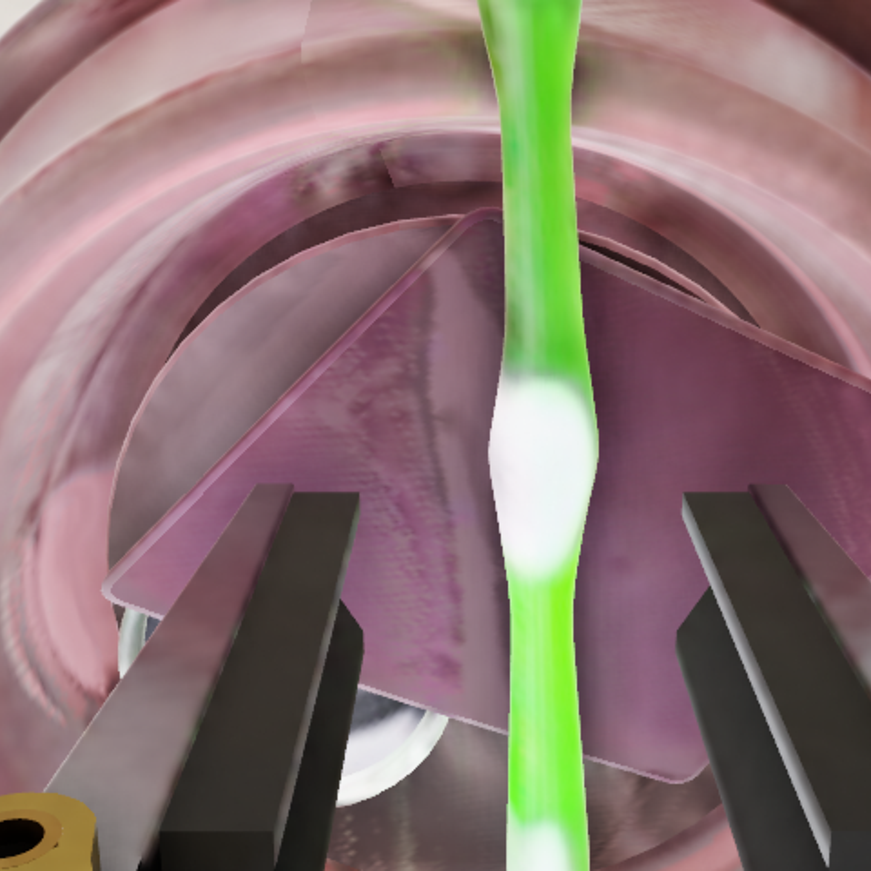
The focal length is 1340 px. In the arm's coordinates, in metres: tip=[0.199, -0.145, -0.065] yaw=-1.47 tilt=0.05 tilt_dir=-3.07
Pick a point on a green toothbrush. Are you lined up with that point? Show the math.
Green toothbrush: at (541, 761)
Going straight down, the gripper lands at: (518, 539)
Error right in the image ~ 0.005 m
Error up in the image ~ -0.035 m
Image right, in the arm's axes = (cos(yaw), sin(yaw)) = (cos(-1.47), sin(-1.47)) = (0.101, -0.995)
Image up, in the arm's axes = (-sin(yaw), cos(yaw)) = (0.995, 0.101)
Move = error right * image right + error up * image up = 0.005 * (0.101, -0.995) + (-0.035) * (0.995, 0.101) = (-0.034, -0.009) m
Goal = tip + move = (0.199, -0.145) + (-0.034, -0.009) = (0.165, -0.154) m
Distance to move = sqrt((-0.034)**2 + (-0.009)**2) = 0.035 m
Lined up (within 0.02 m)? 0.035 >= 0.02, so no
